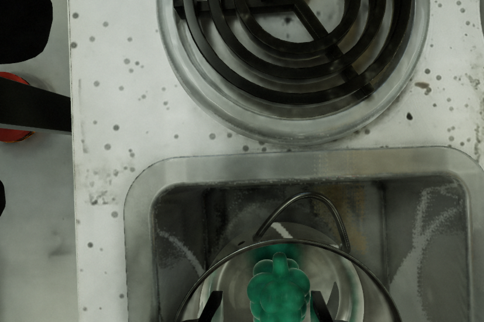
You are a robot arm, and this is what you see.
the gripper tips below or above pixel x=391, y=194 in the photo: below
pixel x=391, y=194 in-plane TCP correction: 93 millimetres right and 66 millimetres up
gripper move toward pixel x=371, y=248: 81 millimetres right, 23 millimetres up and 32 millimetres forward
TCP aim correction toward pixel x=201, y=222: 50 millimetres left and 45 millimetres up
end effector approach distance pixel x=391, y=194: 22 millimetres
